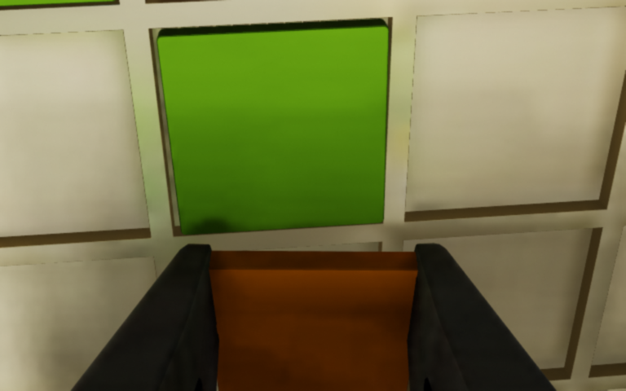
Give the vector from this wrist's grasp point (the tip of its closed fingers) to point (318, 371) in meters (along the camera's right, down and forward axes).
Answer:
(0.001, 0.013, 0.007)

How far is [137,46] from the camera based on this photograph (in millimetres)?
83

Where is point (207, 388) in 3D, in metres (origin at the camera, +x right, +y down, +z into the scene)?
(-0.012, 0.021, 0.084)

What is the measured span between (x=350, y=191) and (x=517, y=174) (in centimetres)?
2.2

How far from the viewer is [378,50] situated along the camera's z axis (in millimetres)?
84

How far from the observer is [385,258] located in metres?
0.09

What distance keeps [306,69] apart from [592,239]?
0.05m

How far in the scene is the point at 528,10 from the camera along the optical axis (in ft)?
0.28

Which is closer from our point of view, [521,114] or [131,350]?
[131,350]

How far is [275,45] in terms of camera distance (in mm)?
83

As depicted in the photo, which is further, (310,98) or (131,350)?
(310,98)

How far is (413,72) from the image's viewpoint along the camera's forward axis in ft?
0.28

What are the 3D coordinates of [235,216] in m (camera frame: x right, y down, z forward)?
(-0.010, 0.003, 0.093)

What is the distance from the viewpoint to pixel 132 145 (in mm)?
91

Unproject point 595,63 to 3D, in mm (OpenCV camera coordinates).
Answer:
(34, -16, 91)

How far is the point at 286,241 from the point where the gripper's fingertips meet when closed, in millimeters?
7

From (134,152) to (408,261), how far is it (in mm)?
35

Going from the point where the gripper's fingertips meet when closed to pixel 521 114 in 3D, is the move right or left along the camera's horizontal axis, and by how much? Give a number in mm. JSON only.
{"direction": "right", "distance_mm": 26}

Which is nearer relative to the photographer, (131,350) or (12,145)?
(131,350)

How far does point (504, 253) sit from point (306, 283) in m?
0.03

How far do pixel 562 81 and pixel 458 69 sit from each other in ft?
0.04

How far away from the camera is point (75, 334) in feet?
0.34

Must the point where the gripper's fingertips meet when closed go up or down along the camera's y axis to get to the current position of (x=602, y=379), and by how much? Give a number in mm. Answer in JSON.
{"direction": "down", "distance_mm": 17}

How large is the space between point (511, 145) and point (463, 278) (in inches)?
1.00

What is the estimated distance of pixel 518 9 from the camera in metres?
0.08
